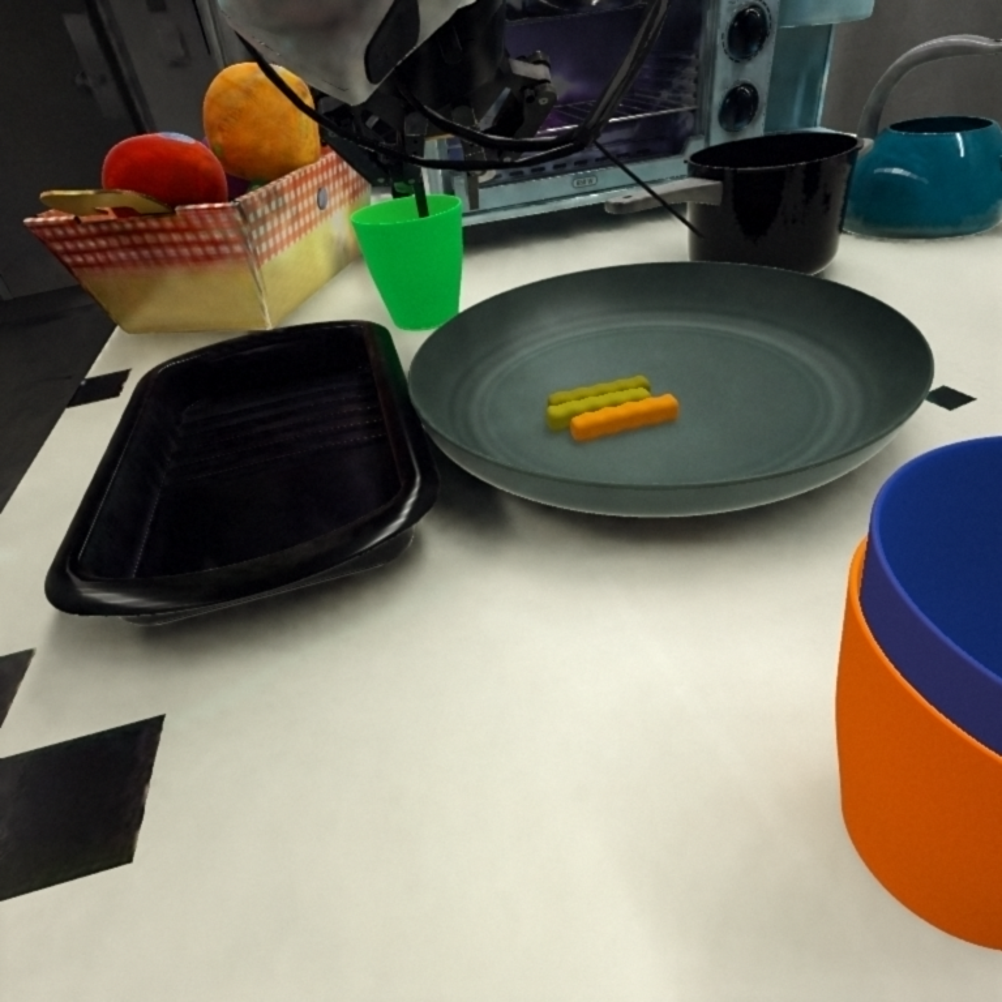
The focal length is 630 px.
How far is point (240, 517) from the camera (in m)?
0.301
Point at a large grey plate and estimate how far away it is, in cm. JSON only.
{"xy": [746, 337], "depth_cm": 37.9}
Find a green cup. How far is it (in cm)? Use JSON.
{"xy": [419, 291], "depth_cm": 44.3}
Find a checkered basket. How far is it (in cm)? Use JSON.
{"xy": [231, 274], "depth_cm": 47.1}
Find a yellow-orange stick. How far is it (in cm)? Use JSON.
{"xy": [585, 428], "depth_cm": 30.2}
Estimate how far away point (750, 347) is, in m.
0.368
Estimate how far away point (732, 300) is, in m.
0.398
